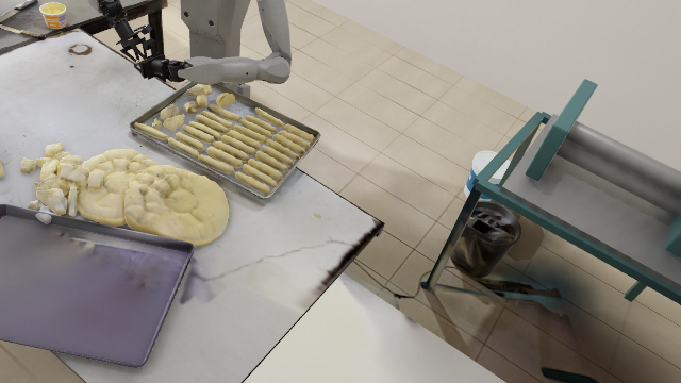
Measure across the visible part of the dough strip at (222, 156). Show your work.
Physical size ≈ 15.2 cm
Opposite edges: (207, 149), (241, 166)
Size in pixels = √((241 − 207)² + (166 − 149)²) = 38 px
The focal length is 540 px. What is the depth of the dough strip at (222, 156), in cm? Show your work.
Depth = focal length × physical size / size in pixels = 540 × 15.2 / 38 = 216.0 cm
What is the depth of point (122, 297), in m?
1.62
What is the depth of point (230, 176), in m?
2.03
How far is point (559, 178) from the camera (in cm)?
247.7
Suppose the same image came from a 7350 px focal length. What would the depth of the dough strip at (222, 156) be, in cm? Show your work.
Depth = focal length × physical size / size in pixels = 7350 × 15.2 / 38 = 2940.0 cm
